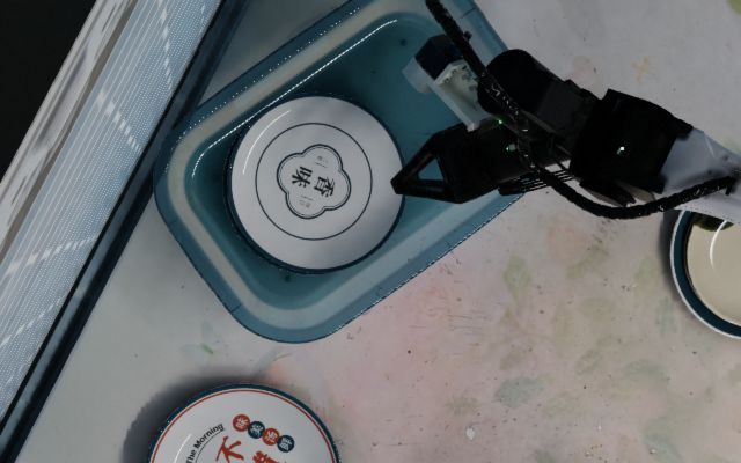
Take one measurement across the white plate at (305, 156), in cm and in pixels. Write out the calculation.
Real size ≈ 18.0 cm
Opposite edges: (316, 92), (316, 272)
Size in pixels = 272 - 92 = 180 px
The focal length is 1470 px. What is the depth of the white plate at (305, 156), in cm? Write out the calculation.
Distance from the camera = focal length * real size / size in pixels = 1470 * 18.0 / 180 = 147.0 cm
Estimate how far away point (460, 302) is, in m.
1.516
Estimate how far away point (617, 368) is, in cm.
153.7
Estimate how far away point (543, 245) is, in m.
1.525
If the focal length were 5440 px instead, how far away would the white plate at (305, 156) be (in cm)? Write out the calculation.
Distance from the camera = focal length * real size / size in pixels = 5440 * 18.0 / 180 = 544.0 cm
